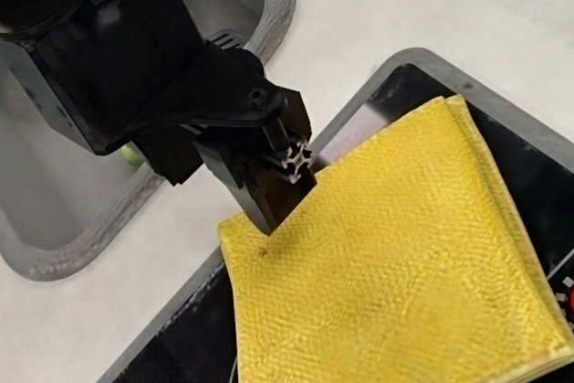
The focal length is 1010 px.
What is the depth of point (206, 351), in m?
0.36
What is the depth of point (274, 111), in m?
0.26
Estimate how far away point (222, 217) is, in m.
0.39
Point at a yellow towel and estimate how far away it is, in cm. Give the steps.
Location: (366, 319)
Endpoints: (237, 353), (522, 221)
Span in pixels = sqrt((522 - 237)^2 + (353 - 221)^2) = 314 px
True span ≈ 10.0 cm
Distance from the camera = focal length * true span / span in pixels = 1010 * 10.0 / 314 = 32.2 cm
